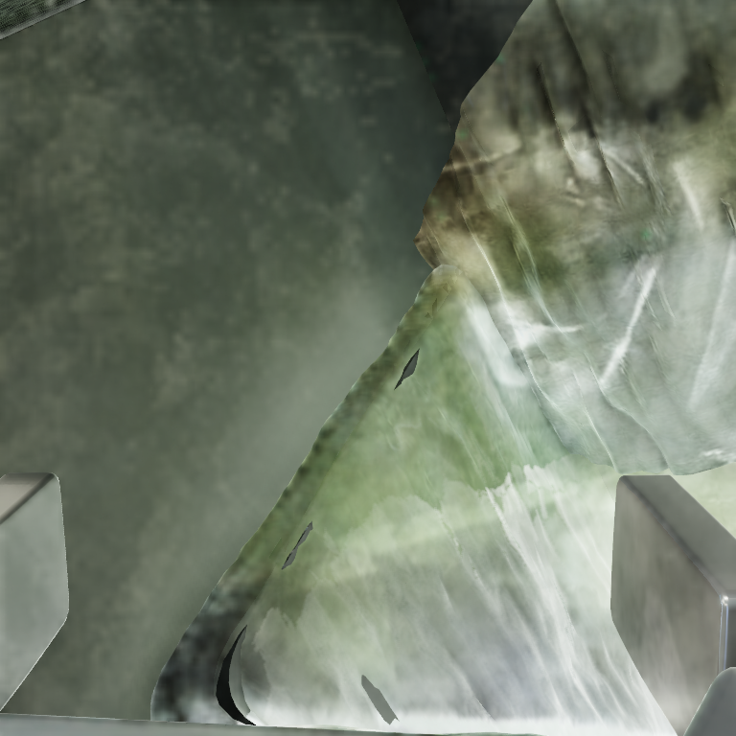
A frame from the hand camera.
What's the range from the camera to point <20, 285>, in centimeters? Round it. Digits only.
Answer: 33
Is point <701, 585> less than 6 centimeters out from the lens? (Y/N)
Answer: N
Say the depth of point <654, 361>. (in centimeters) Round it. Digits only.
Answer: 48
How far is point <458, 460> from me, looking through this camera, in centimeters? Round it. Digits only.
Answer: 48
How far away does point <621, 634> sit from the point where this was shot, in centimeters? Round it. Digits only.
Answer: 12
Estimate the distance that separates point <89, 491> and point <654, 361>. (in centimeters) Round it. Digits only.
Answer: 31
